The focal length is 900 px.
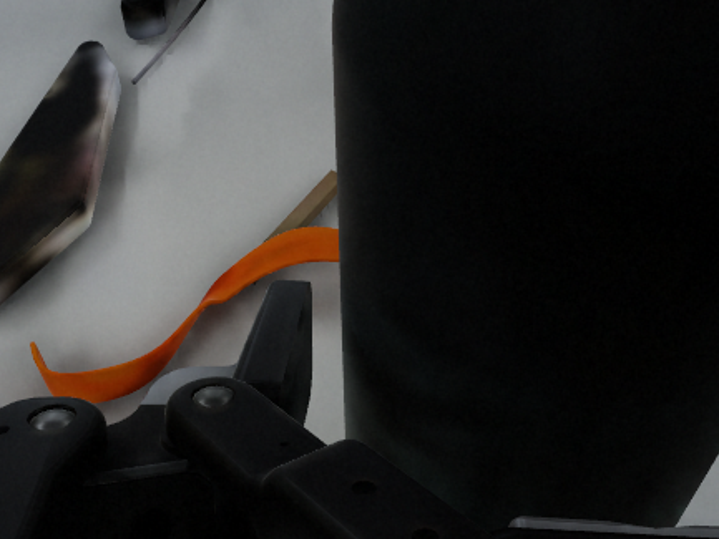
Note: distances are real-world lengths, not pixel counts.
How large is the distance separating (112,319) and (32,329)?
0.092 ft

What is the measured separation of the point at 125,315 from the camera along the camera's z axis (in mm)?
327

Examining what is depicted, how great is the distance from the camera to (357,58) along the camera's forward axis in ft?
0.347

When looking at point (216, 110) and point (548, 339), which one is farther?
point (216, 110)

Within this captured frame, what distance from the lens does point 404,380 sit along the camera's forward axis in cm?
13.7

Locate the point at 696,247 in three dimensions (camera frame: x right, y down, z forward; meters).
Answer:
(0.036, -0.002, 0.096)

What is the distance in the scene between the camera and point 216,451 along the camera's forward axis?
0.331ft

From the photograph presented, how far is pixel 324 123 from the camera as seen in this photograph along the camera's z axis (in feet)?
1.303

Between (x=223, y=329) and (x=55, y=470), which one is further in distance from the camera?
(x=223, y=329)

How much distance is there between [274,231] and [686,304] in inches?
9.93

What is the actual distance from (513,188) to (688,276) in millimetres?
23

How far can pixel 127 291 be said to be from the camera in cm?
33.5

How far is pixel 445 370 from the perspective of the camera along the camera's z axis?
12.7 centimetres

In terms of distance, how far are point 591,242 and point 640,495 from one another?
0.064m

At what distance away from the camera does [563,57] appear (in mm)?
88

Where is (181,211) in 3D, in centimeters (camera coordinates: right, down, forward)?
(-7.2, -2.3, 36.2)

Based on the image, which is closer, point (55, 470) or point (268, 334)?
point (55, 470)

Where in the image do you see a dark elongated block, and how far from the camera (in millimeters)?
(15,231), 334 millimeters
